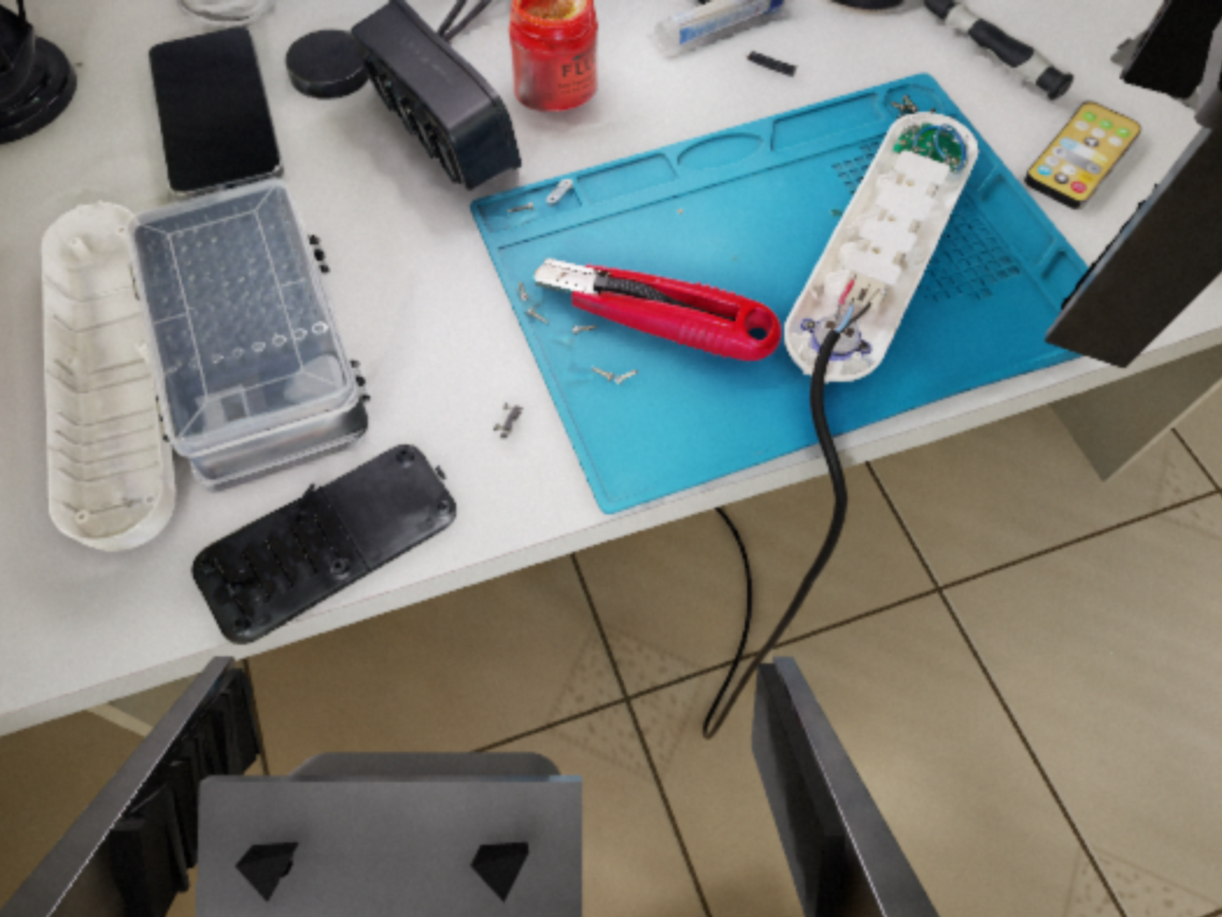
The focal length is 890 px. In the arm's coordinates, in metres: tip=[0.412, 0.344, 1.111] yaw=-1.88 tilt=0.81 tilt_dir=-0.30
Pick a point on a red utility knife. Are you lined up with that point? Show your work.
Red utility knife: at (648, 303)
Going straight down, the gripper lands at: (570, 904)
Gap right in the image: about 0.053 m
Gap up in the image: about 0.275 m
Image right, in the arm's axes = (cos(yaw), sin(yaw)) = (cos(-1.88), sin(-1.88)) = (-0.304, -0.953)
Image up, in the arm's axes = (-sin(yaw), cos(yaw)) = (0.953, -0.304)
Move = gap right * image right + gap up * image up = 0.053 * (-0.304, -0.953) + 0.275 * (0.953, -0.304) = (0.246, -0.134) m
New position = tip + move = (0.412, 0.344) + (0.246, -0.134) = (0.658, 0.210) m
Length of the move = sqrt(0.246^2 + (-0.134)^2) = 0.280 m
Lined up (within 0.02 m)? 0.280 >= 0.02, so no
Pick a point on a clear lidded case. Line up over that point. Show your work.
Clear lidded case: at (252, 352)
Going straight down, the gripper lands at: (570, 904)
Gap right in the image: about -0.147 m
Gap up in the image: about 0.221 m
Image right, in the arm's axes = (cos(yaw), sin(yaw)) = (cos(-1.88), sin(-1.88)) = (-0.304, -0.953)
Image up, in the arm's axes = (-sin(yaw), cos(yaw)) = (0.953, -0.304)
Move = gap right * image right + gap up * image up = -0.147 * (-0.304, -0.953) + 0.221 * (0.953, -0.304) = (0.255, 0.073) m
New position = tip + move = (0.412, 0.344) + (0.255, 0.073) = (0.667, 0.417) m
Length of the move = sqrt(0.255^2 + 0.073^2) = 0.265 m
Already lined up (within 0.02 m)? 0.265 >= 0.02, so no
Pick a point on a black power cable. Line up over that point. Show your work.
Black power cable: at (825, 354)
Going straight down, the gripper lands at: (570, 904)
Gap right in the image: about 0.143 m
Gap up in the image: about 0.235 m
Image right, in the arm's axes = (cos(yaw), sin(yaw)) = (cos(-1.88), sin(-1.88)) = (-0.304, -0.953)
Image up, in the arm's axes = (-sin(yaw), cos(yaw)) = (0.953, -0.304)
Move = gap right * image right + gap up * image up = 0.143 * (-0.304, -0.953) + 0.235 * (0.953, -0.304) = (0.180, -0.208) m
New position = tip + move = (0.412, 0.344) + (0.180, -0.208) = (0.592, 0.136) m
Length of the move = sqrt(0.180^2 + (-0.208)^2) = 0.275 m
Already lined up (within 0.02 m)? 0.275 >= 0.02, so no
